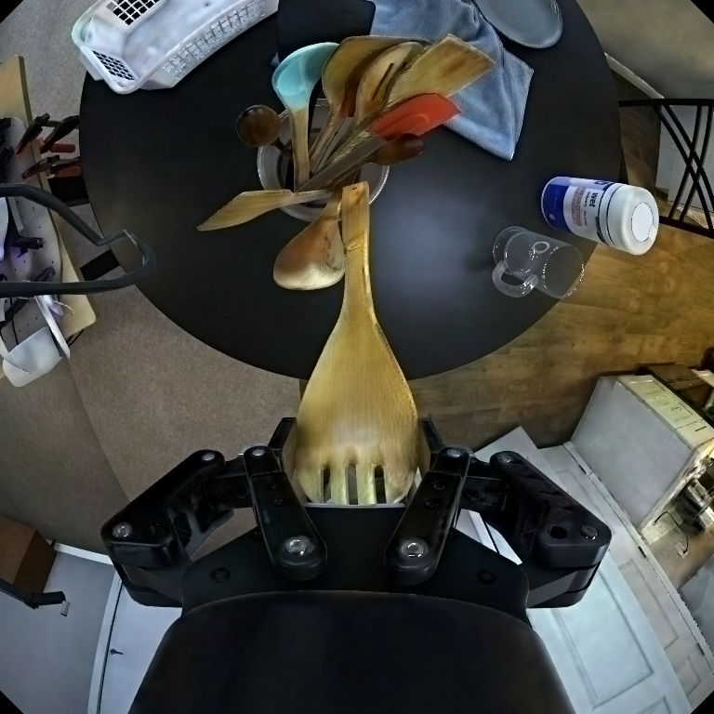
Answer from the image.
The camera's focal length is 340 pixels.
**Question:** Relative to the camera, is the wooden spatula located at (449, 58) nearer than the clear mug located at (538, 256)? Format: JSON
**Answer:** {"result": true}

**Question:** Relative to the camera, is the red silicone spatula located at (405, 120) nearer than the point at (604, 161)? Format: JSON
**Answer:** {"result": true}

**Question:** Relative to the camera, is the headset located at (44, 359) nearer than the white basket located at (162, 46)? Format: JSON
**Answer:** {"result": false}

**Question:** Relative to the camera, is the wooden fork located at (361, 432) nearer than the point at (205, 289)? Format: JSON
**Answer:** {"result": true}

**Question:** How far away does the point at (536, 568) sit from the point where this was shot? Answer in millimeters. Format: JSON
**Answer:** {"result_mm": 67}

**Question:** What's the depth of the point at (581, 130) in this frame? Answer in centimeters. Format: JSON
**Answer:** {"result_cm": 45.2}

